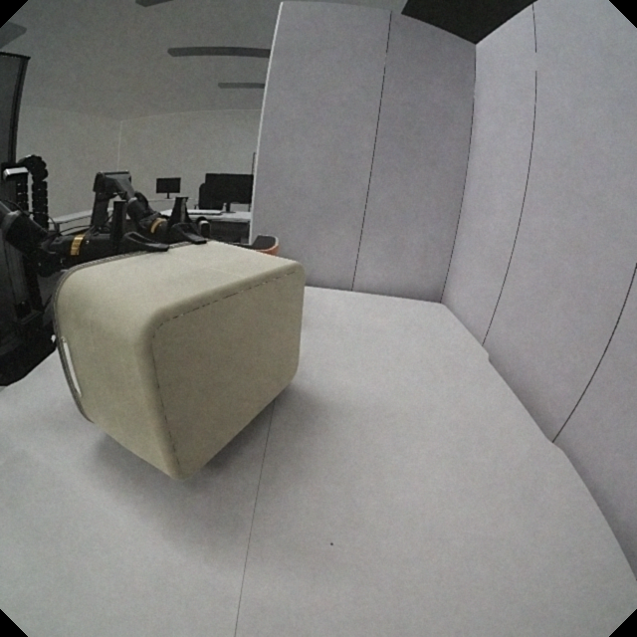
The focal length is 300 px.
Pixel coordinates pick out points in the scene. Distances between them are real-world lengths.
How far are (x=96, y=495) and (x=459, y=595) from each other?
1.592ft

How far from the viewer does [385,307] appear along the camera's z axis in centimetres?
103.3

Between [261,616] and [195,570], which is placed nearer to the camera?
[261,616]

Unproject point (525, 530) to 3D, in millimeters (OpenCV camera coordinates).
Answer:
(308, 317, 285)

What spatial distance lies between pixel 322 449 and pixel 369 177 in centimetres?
90.5

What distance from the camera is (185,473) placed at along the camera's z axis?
29.0 centimetres

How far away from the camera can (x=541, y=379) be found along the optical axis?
56.3 centimetres

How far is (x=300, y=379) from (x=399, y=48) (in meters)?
1.184

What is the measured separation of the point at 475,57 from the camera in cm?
76.6

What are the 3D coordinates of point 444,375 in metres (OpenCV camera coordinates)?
(0.305, 0.139, 0.667)

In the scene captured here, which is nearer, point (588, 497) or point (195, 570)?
point (195, 570)

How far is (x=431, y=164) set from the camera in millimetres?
972

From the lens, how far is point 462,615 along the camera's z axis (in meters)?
0.189

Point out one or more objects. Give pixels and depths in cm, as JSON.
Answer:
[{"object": "beige bin", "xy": [161, 323], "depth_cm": 23.1}]

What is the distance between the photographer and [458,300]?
41.47 inches

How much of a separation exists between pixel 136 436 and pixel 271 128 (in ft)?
3.389

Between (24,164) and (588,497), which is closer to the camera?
(588,497)

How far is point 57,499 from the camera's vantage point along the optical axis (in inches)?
9.49
